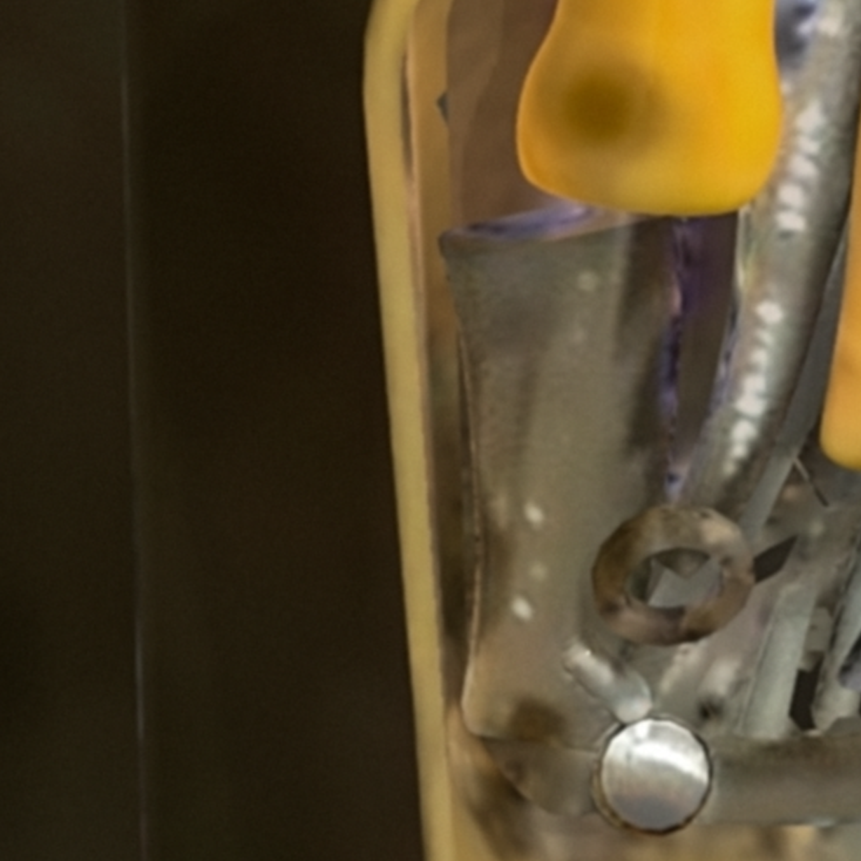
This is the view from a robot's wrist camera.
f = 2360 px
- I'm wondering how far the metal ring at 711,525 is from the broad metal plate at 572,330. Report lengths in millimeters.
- 33 mm
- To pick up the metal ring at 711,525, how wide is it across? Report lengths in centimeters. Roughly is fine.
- 2 cm
